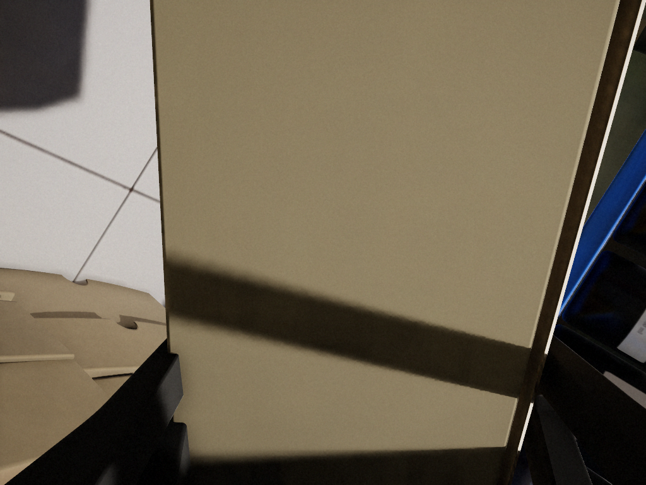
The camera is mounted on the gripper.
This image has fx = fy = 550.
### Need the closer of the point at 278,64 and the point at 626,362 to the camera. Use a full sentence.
Of the point at 278,64 and the point at 626,362, the one in front from the camera's view is the point at 278,64.

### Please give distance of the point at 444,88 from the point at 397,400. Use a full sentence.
The real-world distance between the point at 444,88 and the point at 397,400 is approximately 5.7 centimetres.

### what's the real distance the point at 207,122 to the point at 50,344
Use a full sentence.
The straight-line distance between the point at 207,122 and the point at 50,344 is 29.3 centimetres.

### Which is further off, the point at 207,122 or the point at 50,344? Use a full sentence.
Comparing how far the point at 207,122 and the point at 50,344 are from the camera, the farther is the point at 50,344.

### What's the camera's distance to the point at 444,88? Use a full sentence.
The point at 444,88 has a depth from the camera of 8.2 centimetres.

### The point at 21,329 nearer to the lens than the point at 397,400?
no

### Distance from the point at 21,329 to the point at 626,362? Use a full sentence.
The distance separating the point at 626,362 and the point at 21,329 is roughly 48.0 centimetres.

